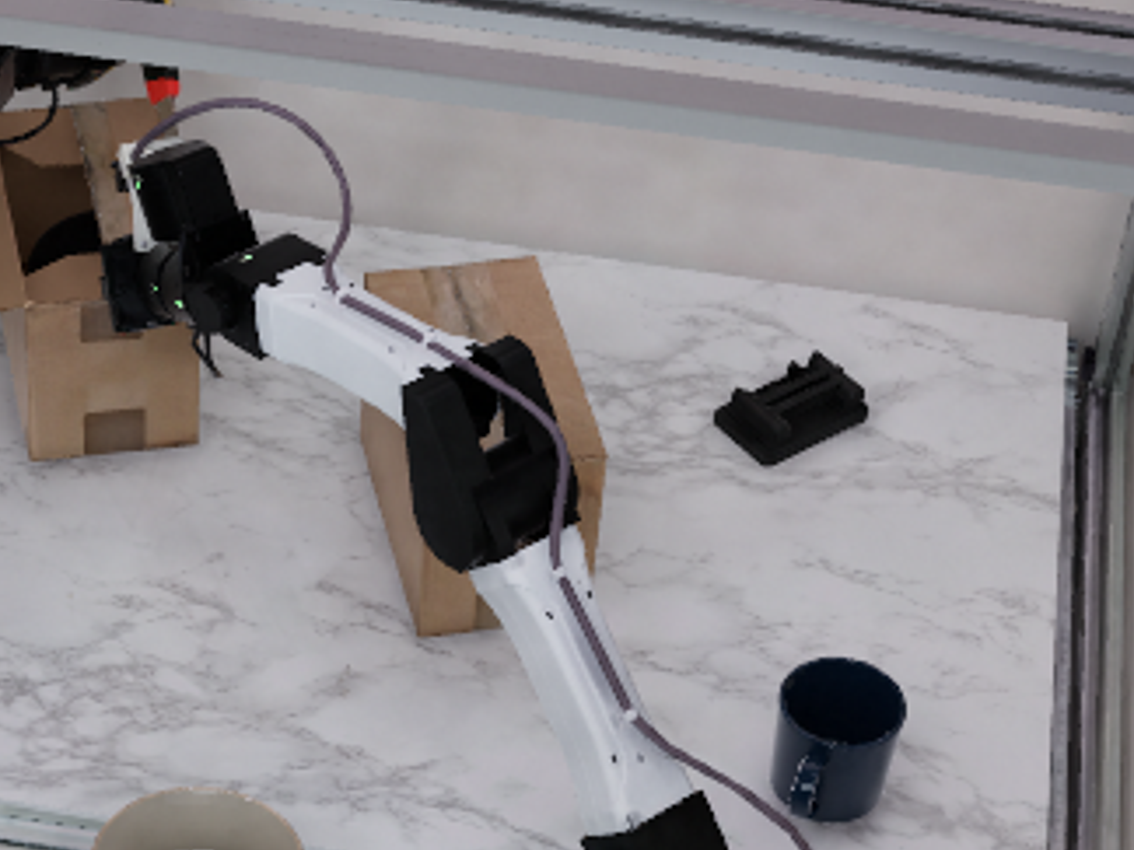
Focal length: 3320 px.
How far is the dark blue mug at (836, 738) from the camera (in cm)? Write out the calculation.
True size ≈ 12.1 cm
Opposite edges: (826, 825), (847, 657)
Size in pixels = √((847 - 826)² + (825 - 657)²) = 169 px
Depth = focal length × true size / size in pixels = 3320 × 12.1 / 169 = 237.7 cm
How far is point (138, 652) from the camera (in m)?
2.467
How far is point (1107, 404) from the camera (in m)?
2.792
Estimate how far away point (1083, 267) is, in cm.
274.7
